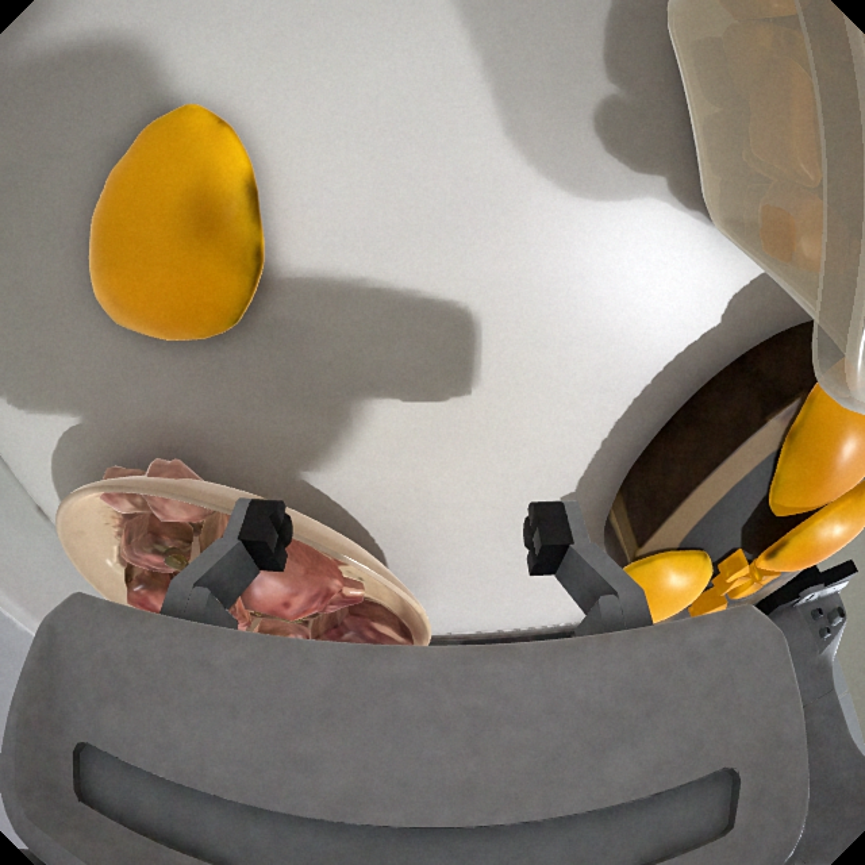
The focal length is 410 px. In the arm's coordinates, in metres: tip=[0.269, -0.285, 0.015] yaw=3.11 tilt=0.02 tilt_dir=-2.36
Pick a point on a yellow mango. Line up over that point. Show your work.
Yellow mango: pixel (198, 285)
Going straight down, the gripper lands at: (409, 409)
Error right in the image ≈ -0.066 m
Error up in the image ≈ 0.064 m
Image right, in the arm's axes = (cos(yaw), sin(yaw)) = (cos(3.11), sin(3.11)) = (-1.000, 0.032)
Image up, in the arm's axes = (-sin(yaw), cos(yaw)) = (-0.032, -1.000)
Move = error right × image right + error up × image up = -0.066 × (-1.000, 0.032) + 0.064 × (-0.032, -1.000) = (0.064, -0.066) m
New position = tip + move = (0.269, -0.285) + (0.064, -0.066) = (0.333, -0.351) m
Length of the move = √(0.064² + (-0.066)²) = 0.092 m
Lined up before the move (within 0.02 m)? 0.092 ≥ 0.02, so no
